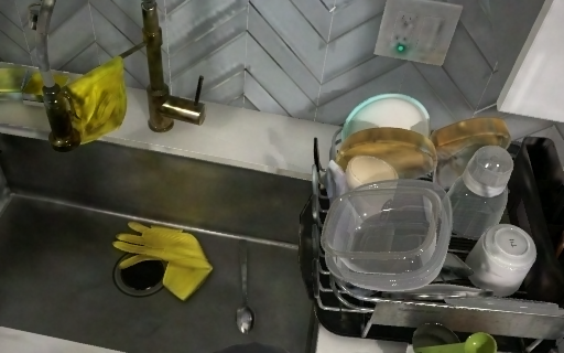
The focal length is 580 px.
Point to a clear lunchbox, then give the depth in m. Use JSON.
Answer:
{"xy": [402, 215], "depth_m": 0.823}

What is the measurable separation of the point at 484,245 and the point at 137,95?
0.734m

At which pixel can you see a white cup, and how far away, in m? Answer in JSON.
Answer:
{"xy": [503, 275], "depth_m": 0.823}

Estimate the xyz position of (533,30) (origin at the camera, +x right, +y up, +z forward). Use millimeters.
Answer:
(264, 153, 608)

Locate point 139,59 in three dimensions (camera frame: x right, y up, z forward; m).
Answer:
(-0.281, 0.231, 1.144)

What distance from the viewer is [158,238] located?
48.43 inches

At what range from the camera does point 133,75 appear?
117.7 cm

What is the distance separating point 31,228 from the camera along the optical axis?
1.233 metres

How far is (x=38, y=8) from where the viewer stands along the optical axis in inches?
43.16

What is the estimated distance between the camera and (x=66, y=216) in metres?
1.262

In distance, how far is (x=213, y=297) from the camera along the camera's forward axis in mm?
1165

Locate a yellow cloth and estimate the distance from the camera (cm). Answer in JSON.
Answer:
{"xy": [104, 88], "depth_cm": 92.9}

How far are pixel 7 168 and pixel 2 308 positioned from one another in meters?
0.298

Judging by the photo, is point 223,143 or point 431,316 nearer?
point 431,316

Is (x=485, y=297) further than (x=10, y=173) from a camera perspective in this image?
No

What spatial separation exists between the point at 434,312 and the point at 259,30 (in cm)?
57.5

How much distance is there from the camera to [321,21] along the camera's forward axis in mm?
1013

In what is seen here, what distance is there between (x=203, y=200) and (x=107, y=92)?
337 millimetres

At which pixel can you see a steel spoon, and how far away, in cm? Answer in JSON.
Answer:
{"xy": [242, 312], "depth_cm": 113.7}

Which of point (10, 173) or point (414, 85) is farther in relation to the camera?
point (10, 173)

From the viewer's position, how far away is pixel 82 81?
89.2cm
